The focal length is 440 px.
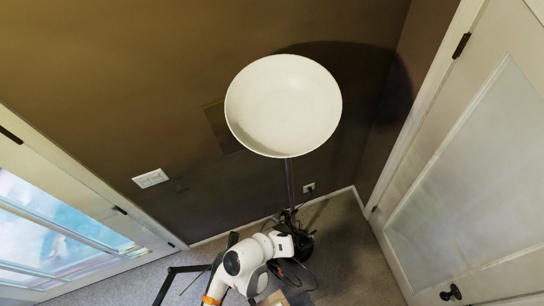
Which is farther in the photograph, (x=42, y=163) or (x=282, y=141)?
(x=42, y=163)

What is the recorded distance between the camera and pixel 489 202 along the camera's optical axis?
125.3cm

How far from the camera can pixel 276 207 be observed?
2633 millimetres

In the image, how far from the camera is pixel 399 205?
2.030 meters

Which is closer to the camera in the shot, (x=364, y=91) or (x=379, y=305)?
(x=364, y=91)

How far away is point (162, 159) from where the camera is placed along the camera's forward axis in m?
1.590

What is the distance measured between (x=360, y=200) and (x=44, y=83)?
2.068 metres

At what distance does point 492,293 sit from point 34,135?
147.3 cm

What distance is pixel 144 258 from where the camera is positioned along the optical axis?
2619 mm

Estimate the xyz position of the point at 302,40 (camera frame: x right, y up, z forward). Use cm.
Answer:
(8.9, 32.1, 125.5)

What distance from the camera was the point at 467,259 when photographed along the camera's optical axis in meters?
1.537

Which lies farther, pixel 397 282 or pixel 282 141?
pixel 397 282

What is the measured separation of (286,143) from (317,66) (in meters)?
0.207

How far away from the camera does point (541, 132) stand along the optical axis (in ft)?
3.092

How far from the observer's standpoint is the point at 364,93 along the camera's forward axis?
5.533 feet

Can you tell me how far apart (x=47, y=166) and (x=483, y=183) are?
1317 millimetres

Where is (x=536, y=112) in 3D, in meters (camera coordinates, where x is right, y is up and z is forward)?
(0.570, 0.086, 0.937)

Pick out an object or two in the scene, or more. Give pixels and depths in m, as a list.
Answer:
- floor lamp (291, 110): 1.136 m
